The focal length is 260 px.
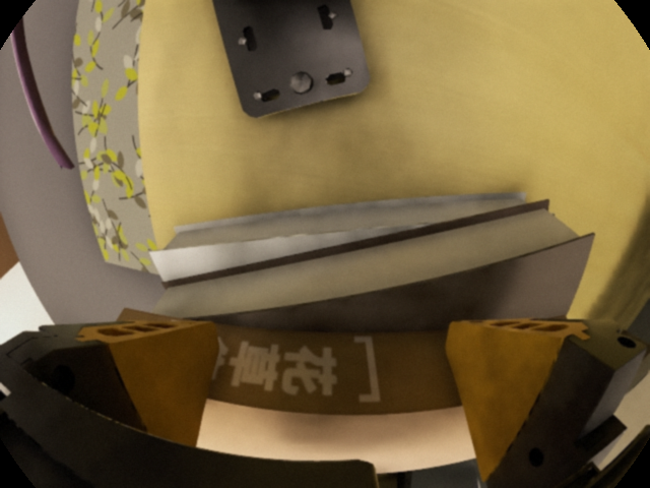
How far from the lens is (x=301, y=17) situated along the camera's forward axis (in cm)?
9.6

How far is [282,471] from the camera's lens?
0.016 meters

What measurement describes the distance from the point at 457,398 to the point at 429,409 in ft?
0.044

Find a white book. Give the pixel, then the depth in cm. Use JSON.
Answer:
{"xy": [234, 251], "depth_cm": 14.5}

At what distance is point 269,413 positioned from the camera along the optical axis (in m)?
0.083

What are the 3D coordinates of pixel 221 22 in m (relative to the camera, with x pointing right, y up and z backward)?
(-0.055, 0.118, -0.096)

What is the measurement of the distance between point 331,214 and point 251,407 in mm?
121

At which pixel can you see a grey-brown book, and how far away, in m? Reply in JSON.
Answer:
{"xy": [340, 298], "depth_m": 0.103}

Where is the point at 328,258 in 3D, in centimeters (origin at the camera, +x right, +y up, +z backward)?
(0.2, -0.8, -14.0)

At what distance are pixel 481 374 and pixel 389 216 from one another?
0.345ft

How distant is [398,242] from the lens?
0.134 metres

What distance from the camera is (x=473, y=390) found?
0.231ft

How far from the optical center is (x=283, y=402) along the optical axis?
3.29 inches

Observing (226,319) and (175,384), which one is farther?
(226,319)

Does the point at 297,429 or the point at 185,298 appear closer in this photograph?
the point at 297,429

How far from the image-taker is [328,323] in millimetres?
111

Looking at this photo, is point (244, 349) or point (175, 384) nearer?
point (175, 384)

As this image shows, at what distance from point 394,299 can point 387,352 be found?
24 millimetres

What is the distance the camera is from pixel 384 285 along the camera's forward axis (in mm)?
110
